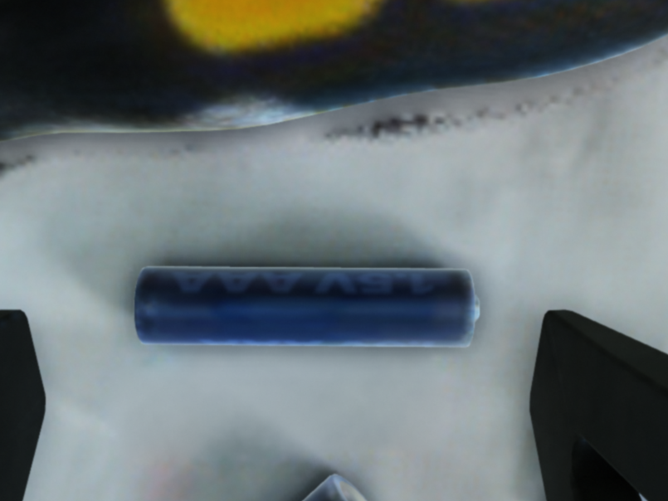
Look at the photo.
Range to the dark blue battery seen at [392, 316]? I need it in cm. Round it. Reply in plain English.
Somewhere near 9 centimetres.
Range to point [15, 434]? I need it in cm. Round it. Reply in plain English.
Somewhere near 8 centimetres.
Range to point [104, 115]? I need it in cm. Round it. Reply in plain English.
Somewhere near 9 centimetres.
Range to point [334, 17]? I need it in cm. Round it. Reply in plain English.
Somewhere near 8 centimetres.
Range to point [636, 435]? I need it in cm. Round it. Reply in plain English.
Somewhere near 6 centimetres.
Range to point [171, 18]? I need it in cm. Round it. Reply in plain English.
Somewhere near 8 centimetres.
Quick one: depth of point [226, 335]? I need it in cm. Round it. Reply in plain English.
Depth: 10 centimetres.
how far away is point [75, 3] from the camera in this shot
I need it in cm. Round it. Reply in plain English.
I'd estimate 8 centimetres.
